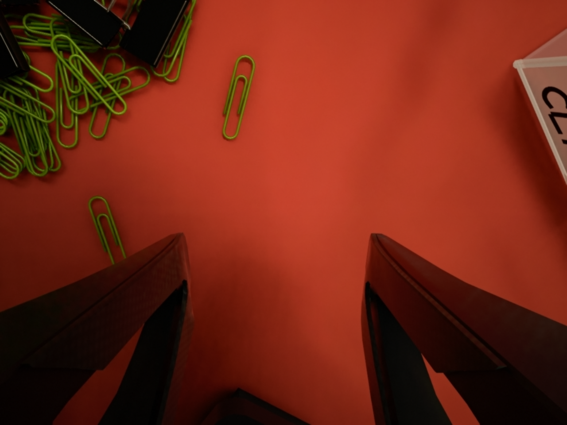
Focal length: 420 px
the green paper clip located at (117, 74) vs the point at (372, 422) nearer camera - the green paper clip located at (117, 74)
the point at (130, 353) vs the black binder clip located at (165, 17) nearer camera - the black binder clip located at (165, 17)
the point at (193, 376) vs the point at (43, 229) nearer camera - the point at (43, 229)
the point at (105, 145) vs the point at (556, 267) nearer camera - the point at (105, 145)
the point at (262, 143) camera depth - 6.6 in
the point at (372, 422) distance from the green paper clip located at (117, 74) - 7.9 in
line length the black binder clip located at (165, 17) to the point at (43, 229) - 3.6 in
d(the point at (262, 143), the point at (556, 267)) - 6.1 in
